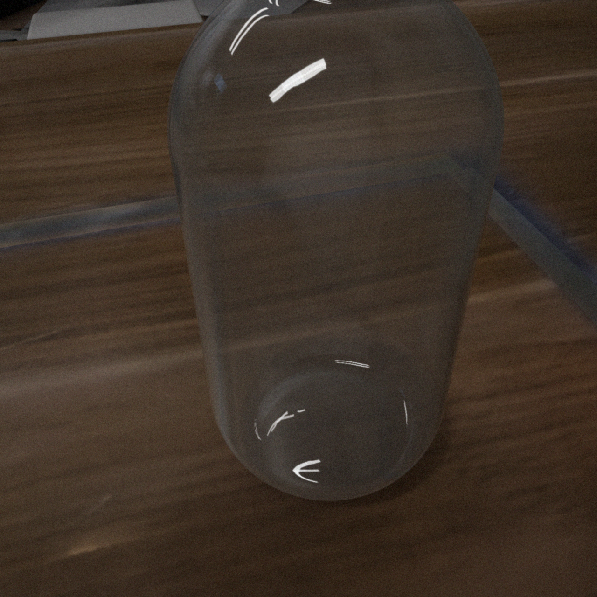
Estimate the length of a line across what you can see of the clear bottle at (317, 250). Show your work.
Actual span ~ 5.4 cm
Edge pixels: (185, 250), (479, 250)
Span in pixels = 479 - 185 = 294 px
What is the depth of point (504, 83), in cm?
36.2
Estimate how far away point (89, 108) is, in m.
0.34
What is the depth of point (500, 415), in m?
0.18
